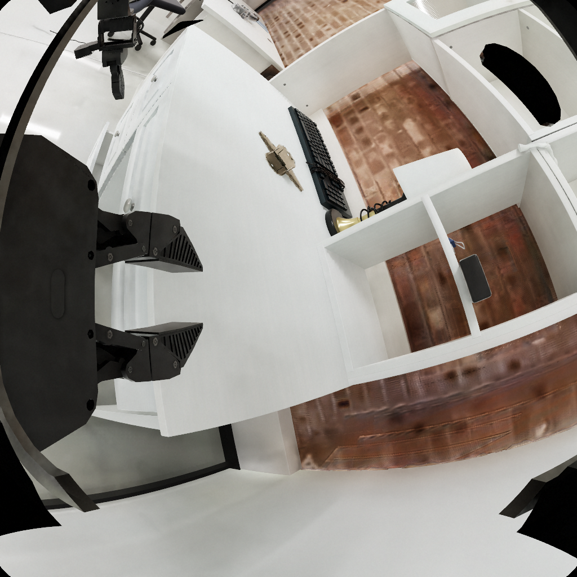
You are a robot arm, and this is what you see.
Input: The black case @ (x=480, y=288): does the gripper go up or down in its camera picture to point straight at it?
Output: up
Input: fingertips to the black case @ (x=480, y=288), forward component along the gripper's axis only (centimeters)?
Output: 16.2 centimeters
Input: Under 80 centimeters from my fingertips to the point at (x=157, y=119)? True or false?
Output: true
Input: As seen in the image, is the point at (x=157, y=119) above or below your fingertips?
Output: above
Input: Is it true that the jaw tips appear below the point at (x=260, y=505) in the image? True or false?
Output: false
